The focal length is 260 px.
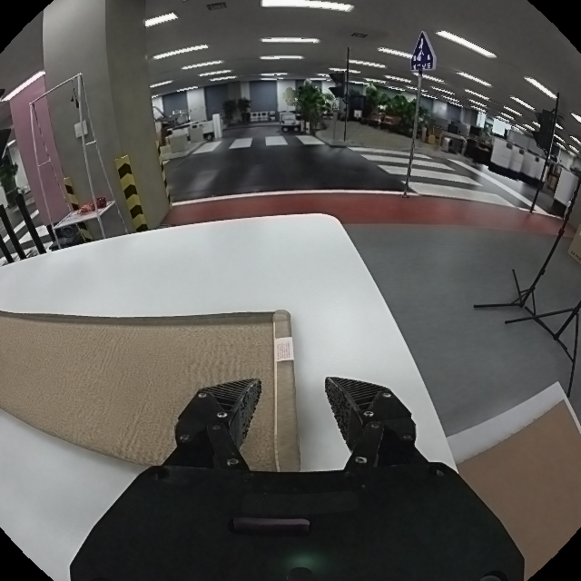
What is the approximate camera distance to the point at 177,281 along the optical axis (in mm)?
333

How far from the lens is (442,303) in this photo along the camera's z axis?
55.18 inches

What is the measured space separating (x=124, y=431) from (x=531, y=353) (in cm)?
184.0

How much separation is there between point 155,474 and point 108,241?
1.778 feet

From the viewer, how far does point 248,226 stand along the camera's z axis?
44.6 cm

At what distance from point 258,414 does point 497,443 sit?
625mm

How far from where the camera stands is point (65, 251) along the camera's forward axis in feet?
1.39

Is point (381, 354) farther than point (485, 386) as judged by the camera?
No

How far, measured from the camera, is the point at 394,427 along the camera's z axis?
0.09 m

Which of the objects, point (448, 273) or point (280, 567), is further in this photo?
point (448, 273)

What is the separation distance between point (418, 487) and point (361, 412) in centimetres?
6.8

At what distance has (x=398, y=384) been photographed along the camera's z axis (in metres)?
0.22

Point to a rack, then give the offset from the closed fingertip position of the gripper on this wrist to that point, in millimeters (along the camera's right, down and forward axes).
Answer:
[98,213], offset (-1401, -627, 1279)

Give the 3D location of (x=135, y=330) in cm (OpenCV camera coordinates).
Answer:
(-17.6, 4.6, 25.5)

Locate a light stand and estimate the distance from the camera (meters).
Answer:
(529,290), 1.225 meters

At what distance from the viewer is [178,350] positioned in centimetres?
23.8

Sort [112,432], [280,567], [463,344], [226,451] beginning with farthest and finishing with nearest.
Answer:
[463,344] > [112,432] > [226,451] > [280,567]

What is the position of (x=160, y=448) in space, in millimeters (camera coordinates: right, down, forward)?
(-103, 125, 159)

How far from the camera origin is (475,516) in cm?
2.7
